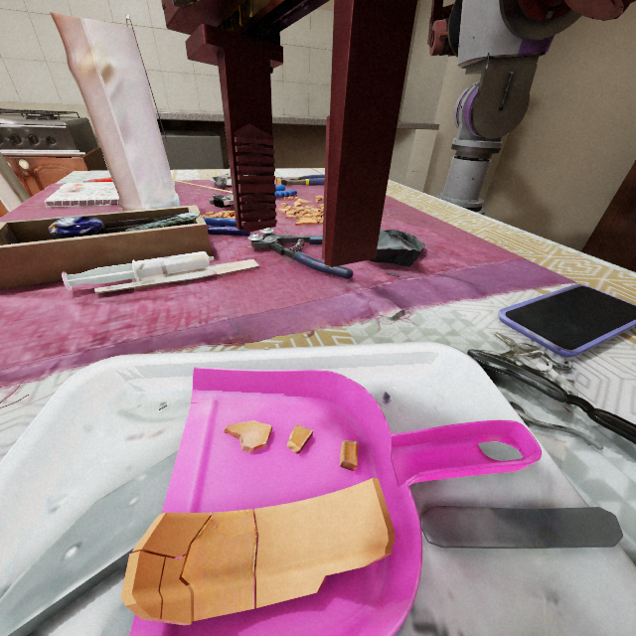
What's the distance to the flat grey strip at (510, 529) from the camera position?
(A) 14.3cm
(B) 23.6cm
(C) 39.0cm
Answer:
A
Measure the straight-line distance from the tall pinkish-white column at (125, 151) to the point at (145, 286).
(A) 26.3cm
(B) 18.7cm
(C) 13.3cm
Answer:
A
Estimate how far from the lens the point at (493, 239) is.
(A) 24.9cm
(B) 52.4cm
(C) 11.8cm
Answer:
B
Tell me how much more distant the white spiral notebook at (87, 190) is than the tall pinkish-white column at (125, 151).
(A) 17.7cm
(B) 29.4cm
(C) 81.6cm
(D) 49.0cm
Answer:
A
What distance is the point at (322, 514) from the camera at?
(A) 7.6cm
(B) 13.9cm
(C) 4.2cm
Answer:
B
